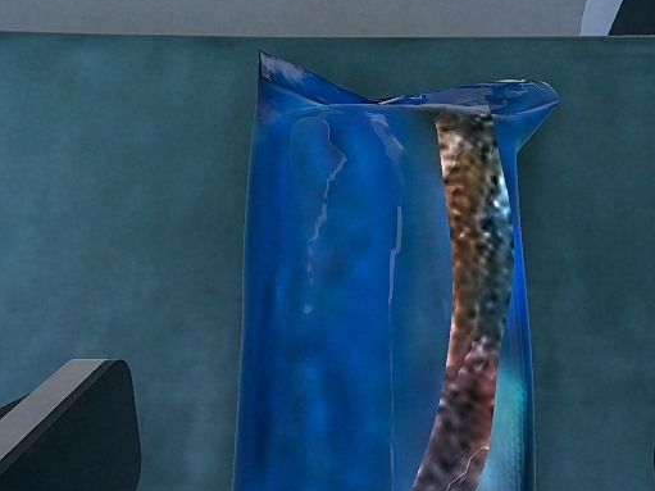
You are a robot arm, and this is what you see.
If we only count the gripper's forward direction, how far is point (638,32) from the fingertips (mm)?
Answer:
That'd be 359 mm.
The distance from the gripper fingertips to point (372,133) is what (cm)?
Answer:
Roughly 4.5 cm.
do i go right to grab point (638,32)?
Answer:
yes
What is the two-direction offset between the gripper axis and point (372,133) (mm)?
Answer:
It's 4 mm left and 40 mm up.
